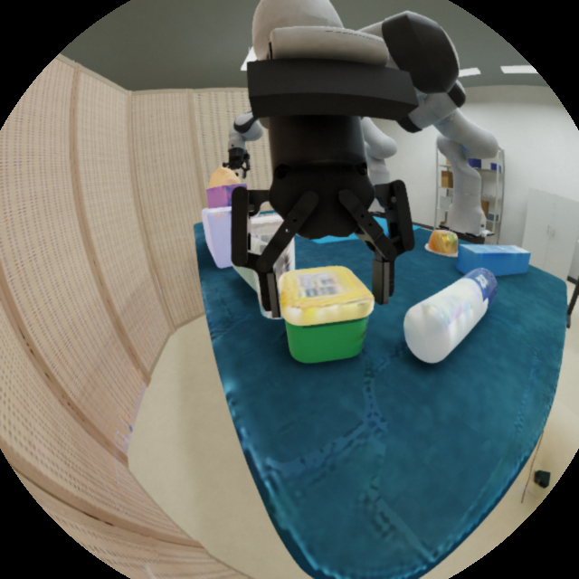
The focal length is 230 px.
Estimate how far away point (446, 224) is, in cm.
71.2
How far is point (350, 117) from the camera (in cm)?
12.1
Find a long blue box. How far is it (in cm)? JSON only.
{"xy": [468, 262], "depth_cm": 31.0}
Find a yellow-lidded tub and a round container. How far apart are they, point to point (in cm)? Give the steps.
Yellow-lidded tub: pixel (331, 342), depth ≈ 17.4 cm
Round container: pixel (441, 242), depth ≈ 41.9 cm
Offset across the image ≈ 33.5 cm
Depth offset = 41.9 − 17.4 = 24.5 cm
Straight-line distance = √(offset across the image² + depth offset²) = √(33.5² + 24.5²) = 41.5 cm
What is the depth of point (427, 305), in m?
0.15
